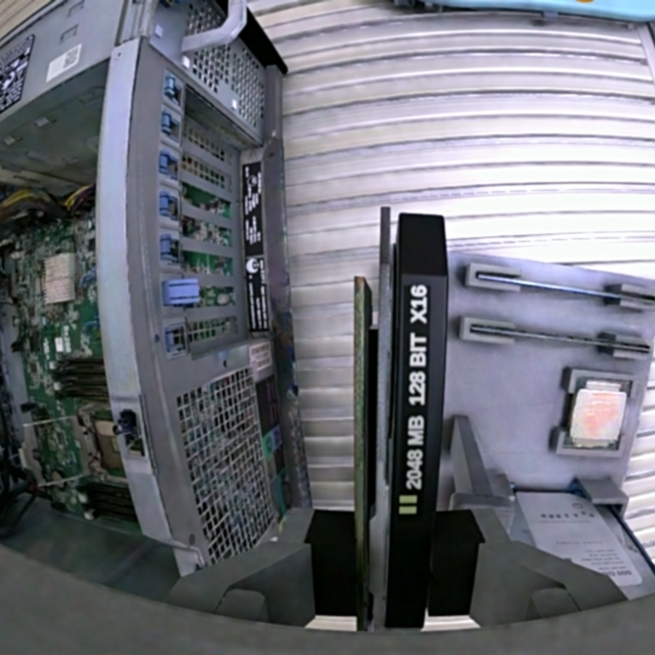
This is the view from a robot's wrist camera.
* **required lateral move for the ram stick @ (577, 338):** right
* **fingertip plane to the cpu chip:** 18.5 centimetres
* **jaw tips to the ram stick @ (577, 338) forward along the tool axis:** 17.4 centimetres
* **the ram stick @ (577, 338) height off gripper centerline, wrist view:** 3.4 centimetres up
* **sideways alignment to the cpu chip:** 16.0 centimetres to the right
